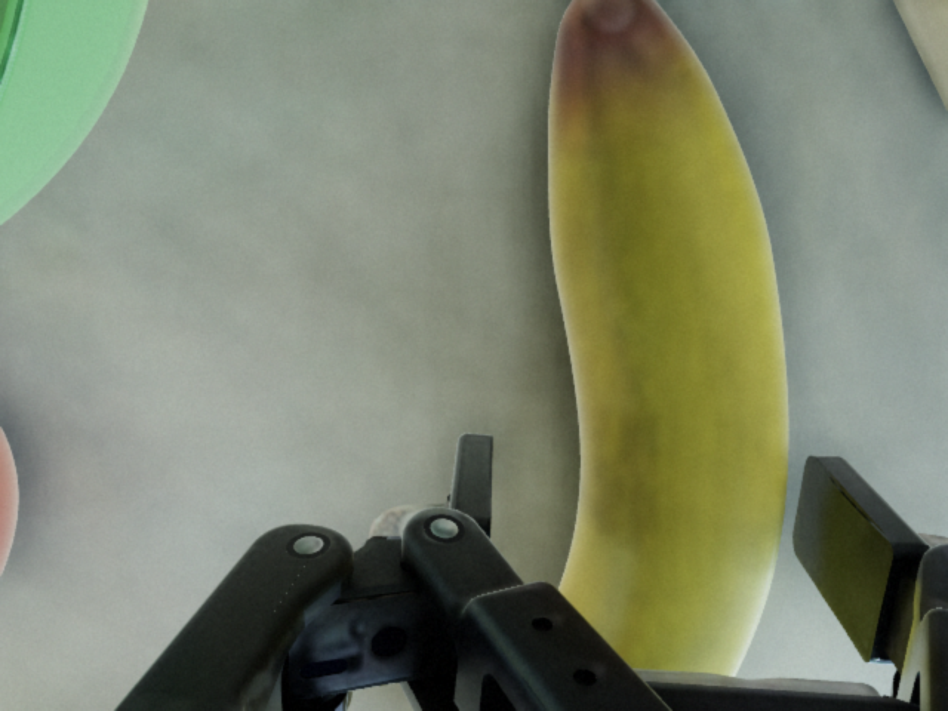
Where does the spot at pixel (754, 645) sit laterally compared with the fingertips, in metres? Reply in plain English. The arm's lateral step to align the jaws with the spot at pixel (754, 645) is 0.032 m right.
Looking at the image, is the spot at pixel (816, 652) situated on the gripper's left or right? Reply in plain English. To grasp the spot at pixel (816, 652), the jaws have to slide right.
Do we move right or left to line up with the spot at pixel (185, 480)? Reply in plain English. With the gripper as reference, the spot at pixel (185, 480) sits to the left.
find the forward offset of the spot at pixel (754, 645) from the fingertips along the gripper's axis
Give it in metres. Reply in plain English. Measured along the approach axis, the fingertips are short of the spot at pixel (754, 645) by 0.012 m.
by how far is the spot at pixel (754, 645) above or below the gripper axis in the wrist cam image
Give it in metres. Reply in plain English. The gripper's vertical error to the spot at pixel (754, 645), expressed in its own frame, is 0.050 m down.
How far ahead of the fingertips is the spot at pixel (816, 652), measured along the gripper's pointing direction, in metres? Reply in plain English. In the gripper's forward direction, the gap from the tips to the spot at pixel (816, 652) measures 0.012 m.
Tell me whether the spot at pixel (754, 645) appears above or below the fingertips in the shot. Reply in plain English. The spot at pixel (754, 645) appears below the fingertips in the shot.
